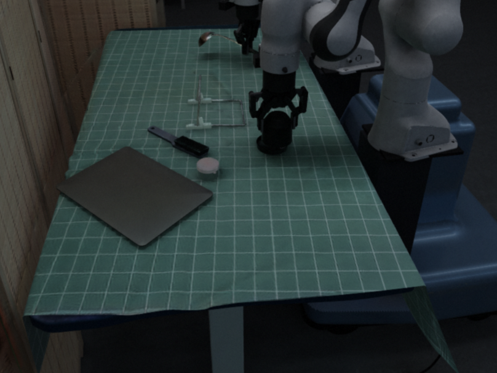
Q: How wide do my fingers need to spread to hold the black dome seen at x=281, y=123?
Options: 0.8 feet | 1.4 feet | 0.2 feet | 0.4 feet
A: 0.2 feet
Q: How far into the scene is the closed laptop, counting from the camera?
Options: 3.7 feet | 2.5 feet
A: 3.7 feet
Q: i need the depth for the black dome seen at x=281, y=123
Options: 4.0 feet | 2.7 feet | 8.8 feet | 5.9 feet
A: 4.0 feet
